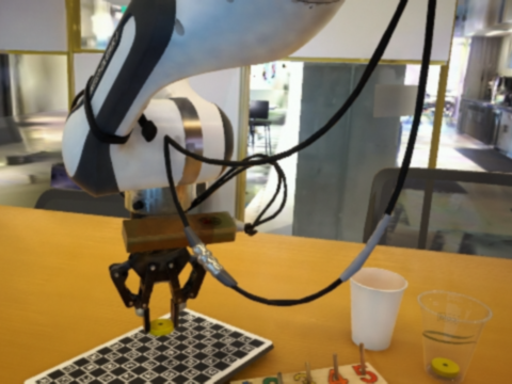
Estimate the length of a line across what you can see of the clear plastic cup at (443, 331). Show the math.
Real size ≈ 12.3 cm
Edge pixels: (425, 371), (460, 294)
Apparent size = √((460 − 425)² + (371 − 294)²) = 85 px
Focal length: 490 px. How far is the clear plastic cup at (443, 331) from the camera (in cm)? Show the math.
Distance from the camera = focal length × real size / apparent size = 490 × 12.3 / 85 = 70.9 cm
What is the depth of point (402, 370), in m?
0.719
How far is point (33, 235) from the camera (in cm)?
124.3
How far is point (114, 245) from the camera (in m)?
1.185
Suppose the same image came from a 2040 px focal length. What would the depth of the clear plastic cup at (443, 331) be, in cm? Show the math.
Distance from the camera = focal length × real size / apparent size = 2040 × 12.3 / 85 = 295.2 cm
